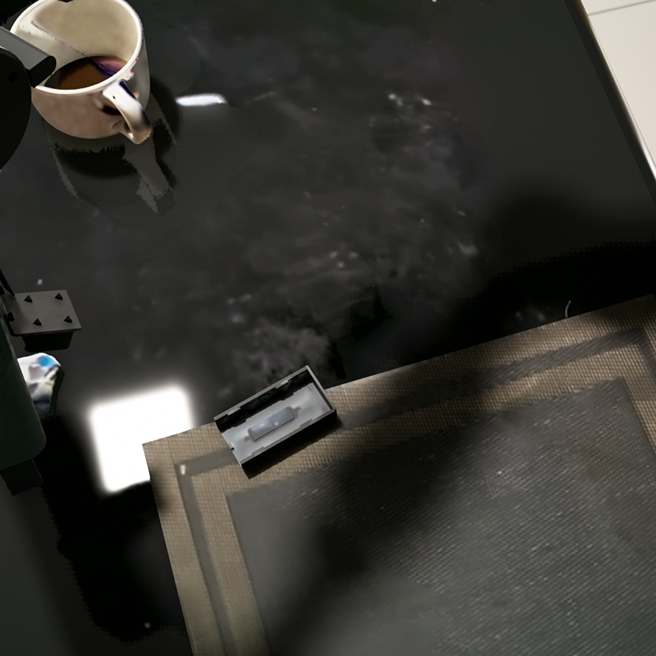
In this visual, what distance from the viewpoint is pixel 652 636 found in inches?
25.49

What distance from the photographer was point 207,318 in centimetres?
75.9

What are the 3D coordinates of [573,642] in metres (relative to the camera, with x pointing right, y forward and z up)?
(0.130, 0.649, -0.166)

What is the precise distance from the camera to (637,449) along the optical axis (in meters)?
0.697

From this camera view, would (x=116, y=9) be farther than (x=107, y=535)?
Yes

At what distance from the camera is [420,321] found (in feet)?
2.455

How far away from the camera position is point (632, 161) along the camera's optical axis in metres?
0.794

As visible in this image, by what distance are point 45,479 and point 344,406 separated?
18.0 cm

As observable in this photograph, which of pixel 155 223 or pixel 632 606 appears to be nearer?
pixel 632 606

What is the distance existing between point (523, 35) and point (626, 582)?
388mm

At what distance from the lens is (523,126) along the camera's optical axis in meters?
0.812

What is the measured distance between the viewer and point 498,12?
860 millimetres

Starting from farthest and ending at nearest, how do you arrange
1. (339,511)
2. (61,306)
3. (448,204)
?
(448,204), (339,511), (61,306)

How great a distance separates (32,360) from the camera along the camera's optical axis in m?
0.746

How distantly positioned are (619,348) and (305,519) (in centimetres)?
21.2

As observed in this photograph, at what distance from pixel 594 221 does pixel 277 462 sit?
25.3 cm

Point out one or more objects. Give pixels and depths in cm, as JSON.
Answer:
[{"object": "black battery cover", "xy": [250, 431], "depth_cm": 71.6}]

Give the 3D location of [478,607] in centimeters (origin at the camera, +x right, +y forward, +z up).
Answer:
(8.1, 66.1, -15.1)
